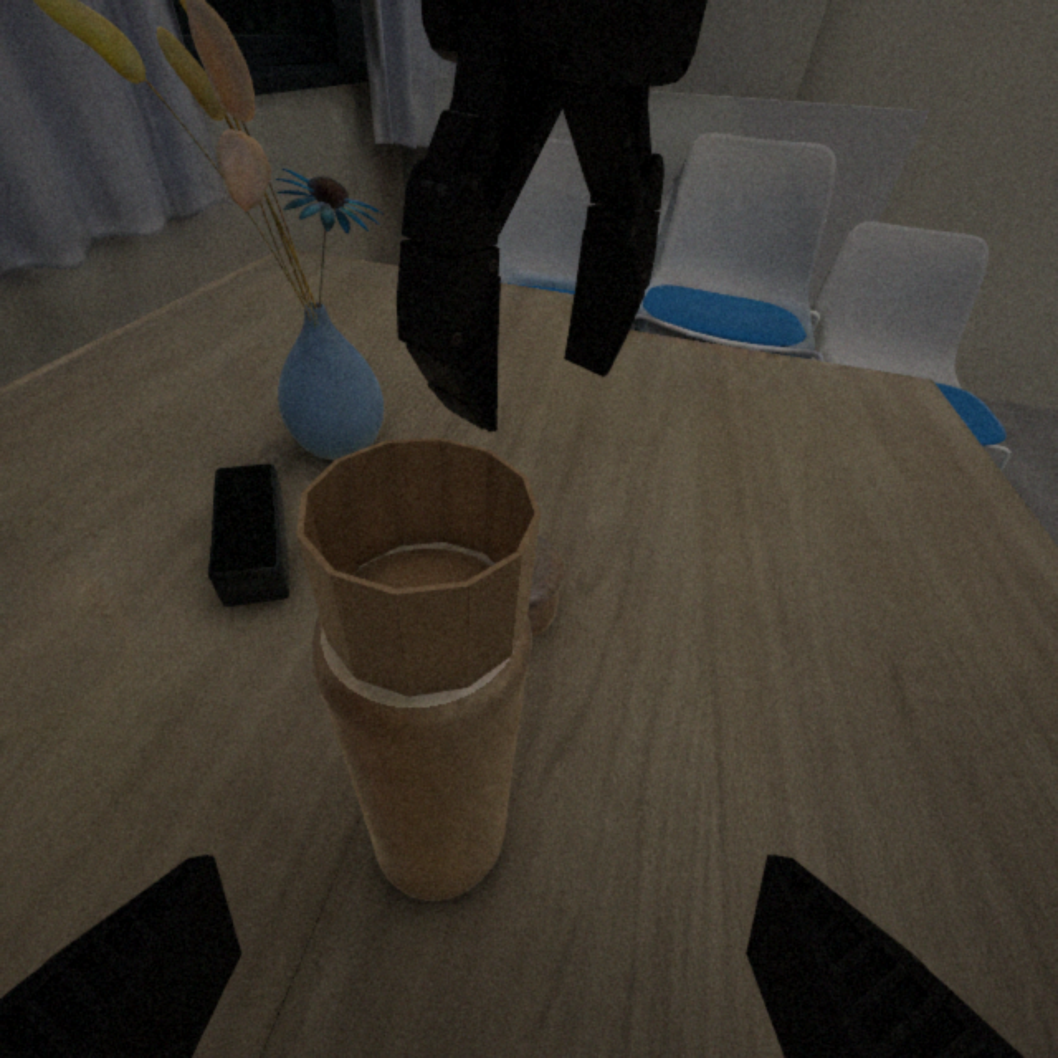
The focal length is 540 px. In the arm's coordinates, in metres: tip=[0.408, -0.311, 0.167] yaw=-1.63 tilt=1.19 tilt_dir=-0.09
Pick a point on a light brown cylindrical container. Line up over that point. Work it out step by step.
Light brown cylindrical container: pixel (427, 673)
Going straight down, the gripper lands at: (482, 955)
Offset right in the image ≈ -0.019 m
Offset up in the image ≈ 0.026 m
Image right, in the arm's axes = (cos(yaw), sin(yaw)) = (cos(-1.63), sin(-1.63)) = (-0.059, -0.998)
Image up, in the arm's axes = (-sin(yaw), cos(yaw)) = (0.998, -0.059)
Move = offset right · image right + offset up · image up = -0.019 · (-0.059, -0.998) + 0.026 · (0.998, -0.059) = (0.027, 0.017) m
New position = tip + move = (0.408, -0.311) + (0.027, 0.017) = (0.435, -0.294) m
Length of the move = √(0.027² + 0.017²) = 0.032 m
Already lined up (within 0.02 m)? 0.032 ≥ 0.02, so no
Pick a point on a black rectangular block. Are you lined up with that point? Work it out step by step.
Black rectangular block: pixel (238, 533)
Going straight down, the gripper lands at: (482, 955)
Offset right in the image ≈ -0.178 m
Offset up in the image ≈ 0.218 m
Image right, in the arm's axes = (cos(yaw), sin(yaw)) = (cos(-1.63), sin(-1.63)) = (-0.059, -0.998)
Image up, in the arm's axes = (-sin(yaw), cos(yaw)) = (0.998, -0.059)
Move = offset right · image right + offset up · image up = -0.178 · (-0.059, -0.998) + 0.218 · (0.998, -0.059) = (0.228, 0.165) m
New position = tip + move = (0.408, -0.311) + (0.228, 0.165) = (0.636, -0.146) m
Length of the move = √(0.228² + 0.165²) = 0.281 m
Lined up (within 0.02 m)? 0.281 ≥ 0.02, so no
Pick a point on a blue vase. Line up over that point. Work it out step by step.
Blue vase: pixel (314, 409)
Going straight down, the gripper lands at: (482, 955)
Offset right in the image ≈ -0.154 m
Offset up in the image ≈ 0.329 m
Image right, in the arm's axes = (cos(yaw), sin(yaw)) = (cos(-1.63), sin(-1.63)) = (-0.059, -0.998)
Image up, in the arm's axes = (-sin(yaw), cos(yaw)) = (0.998, -0.059)
Move = offset right · image right + offset up · image up = -0.154 · (-0.059, -0.998) + 0.329 · (0.998, -0.059) = (0.337, 0.134) m
New position = tip + move = (0.408, -0.311) + (0.337, 0.134) = (0.745, -0.177) m
Length of the move = √(0.337² + 0.134²) = 0.363 m
Already lined up (within 0.02 m)? 0.363 ≥ 0.02, so no
